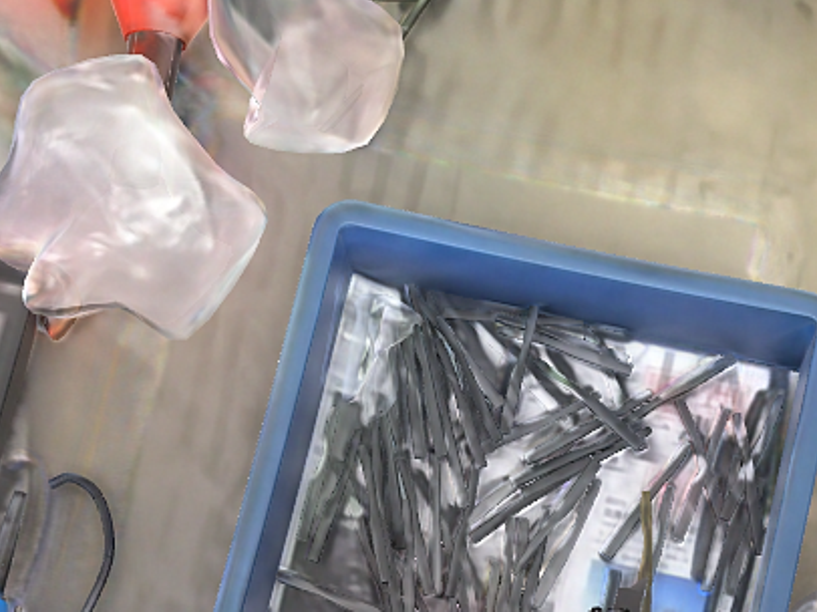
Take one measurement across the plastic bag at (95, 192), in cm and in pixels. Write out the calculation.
Actual size ≈ 16.5 cm
Endpoints: (20, 96), (200, 326)
Apparent size = sqrt((200 - 20)^2 + (326 - 96)^2) = 292 px
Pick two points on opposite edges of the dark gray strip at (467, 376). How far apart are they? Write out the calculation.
Actual size ≈ 7.8 cm
Endpoints: (439, 316), (498, 441)
Apparent size = sqrt((498 - 439)^2 + (441 - 316)^2) = 138 px
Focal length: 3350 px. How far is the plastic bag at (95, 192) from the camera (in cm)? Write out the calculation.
Depth = focal length * actual size / apparent size = 3350 * 16.5 / 292 = 189.3 cm
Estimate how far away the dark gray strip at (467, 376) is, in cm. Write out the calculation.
Depth = focal length * actual size / apparent size = 3350 * 7.8 / 138 = 189.3 cm
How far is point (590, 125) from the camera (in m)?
1.905
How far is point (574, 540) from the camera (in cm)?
180.9
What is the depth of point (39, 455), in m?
1.849
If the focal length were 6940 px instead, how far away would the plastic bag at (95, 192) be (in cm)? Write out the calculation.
Depth = focal length * actual size / apparent size = 6940 * 16.5 / 292 = 392.2 cm
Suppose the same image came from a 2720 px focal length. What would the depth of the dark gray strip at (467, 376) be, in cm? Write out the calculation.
Depth = focal length * actual size / apparent size = 2720 * 7.8 / 138 = 153.7 cm
